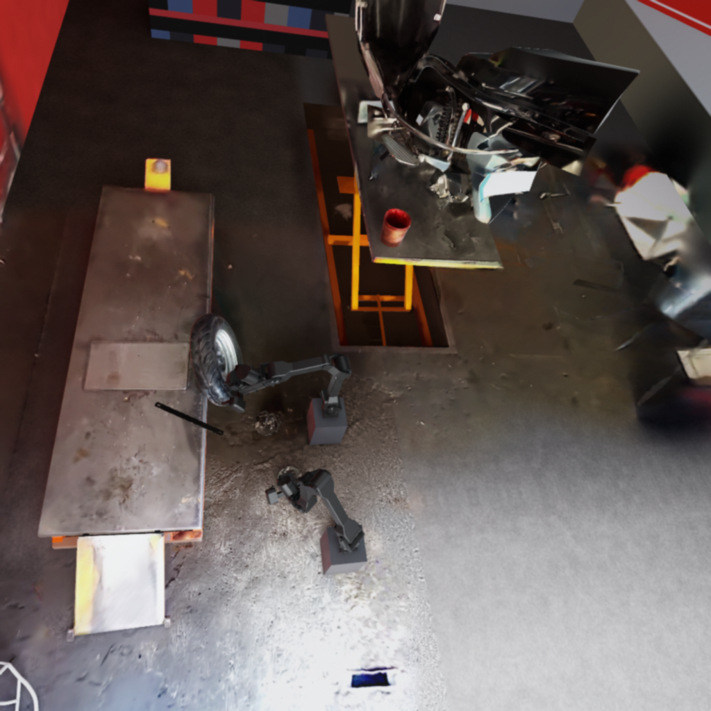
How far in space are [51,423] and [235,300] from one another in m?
1.011

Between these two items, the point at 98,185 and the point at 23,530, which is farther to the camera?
the point at 98,185

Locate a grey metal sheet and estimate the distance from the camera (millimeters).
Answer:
(156, 359), 2382 millimeters

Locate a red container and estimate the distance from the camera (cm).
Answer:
(389, 228), 225.6 cm

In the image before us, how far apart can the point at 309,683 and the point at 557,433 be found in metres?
1.637

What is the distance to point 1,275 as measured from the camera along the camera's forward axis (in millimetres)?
2659

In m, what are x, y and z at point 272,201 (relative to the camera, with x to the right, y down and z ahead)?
(-0.487, -0.903, 3.294)

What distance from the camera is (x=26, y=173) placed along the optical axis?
3024mm

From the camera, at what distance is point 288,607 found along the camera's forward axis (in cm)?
214.8

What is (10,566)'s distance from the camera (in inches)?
79.95

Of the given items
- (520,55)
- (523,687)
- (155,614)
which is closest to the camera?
(520,55)

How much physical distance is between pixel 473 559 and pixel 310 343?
4.130 ft

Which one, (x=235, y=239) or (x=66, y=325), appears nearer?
(x=66, y=325)

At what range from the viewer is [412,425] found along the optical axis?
268.6cm

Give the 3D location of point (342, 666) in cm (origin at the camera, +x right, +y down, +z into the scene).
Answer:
(-4.8, 115.2, 207.9)

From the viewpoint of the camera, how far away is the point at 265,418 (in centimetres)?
250.7

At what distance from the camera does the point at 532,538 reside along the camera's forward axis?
2.504 metres

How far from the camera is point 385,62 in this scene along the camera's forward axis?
2.489 m

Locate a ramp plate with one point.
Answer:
(135, 568)

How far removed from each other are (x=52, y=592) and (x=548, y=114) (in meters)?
2.384
